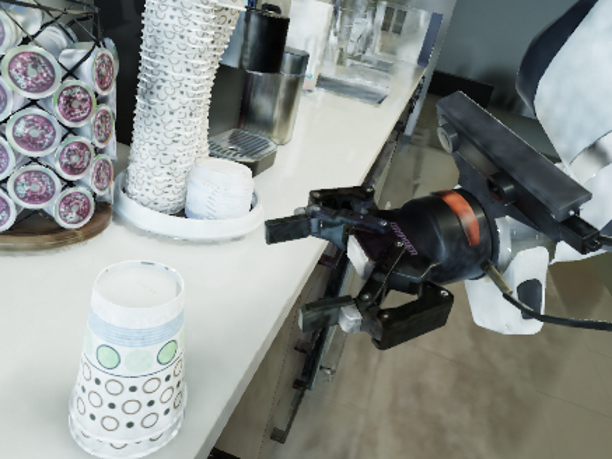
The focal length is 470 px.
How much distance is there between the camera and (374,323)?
313 mm

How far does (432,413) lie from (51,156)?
1.545 m

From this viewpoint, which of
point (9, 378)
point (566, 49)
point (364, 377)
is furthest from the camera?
point (364, 377)

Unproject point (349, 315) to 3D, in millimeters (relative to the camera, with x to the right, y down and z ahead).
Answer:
(29, 57, 315)

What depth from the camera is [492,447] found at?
1.604 m

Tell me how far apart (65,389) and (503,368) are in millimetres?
1951

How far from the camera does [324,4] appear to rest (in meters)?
1.623

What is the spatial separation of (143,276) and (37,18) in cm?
40.7

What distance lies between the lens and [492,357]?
2.050m

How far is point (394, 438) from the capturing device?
154.5 cm

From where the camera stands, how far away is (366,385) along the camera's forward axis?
1.731 m

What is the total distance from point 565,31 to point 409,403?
156.6 cm

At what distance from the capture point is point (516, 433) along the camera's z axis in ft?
5.529

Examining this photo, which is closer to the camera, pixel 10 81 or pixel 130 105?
pixel 10 81

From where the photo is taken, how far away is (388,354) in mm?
1913

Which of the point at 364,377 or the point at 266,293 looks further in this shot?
the point at 364,377

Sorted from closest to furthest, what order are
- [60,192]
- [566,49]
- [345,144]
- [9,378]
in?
[566,49] → [9,378] → [60,192] → [345,144]

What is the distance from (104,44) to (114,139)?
0.115m

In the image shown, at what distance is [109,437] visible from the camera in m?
0.350

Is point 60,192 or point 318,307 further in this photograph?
point 60,192

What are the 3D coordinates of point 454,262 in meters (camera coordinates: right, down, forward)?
(0.111, 0.024, 0.355)

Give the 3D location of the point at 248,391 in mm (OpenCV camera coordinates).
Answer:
(-76, 214, 633)

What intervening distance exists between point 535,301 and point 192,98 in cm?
46.5
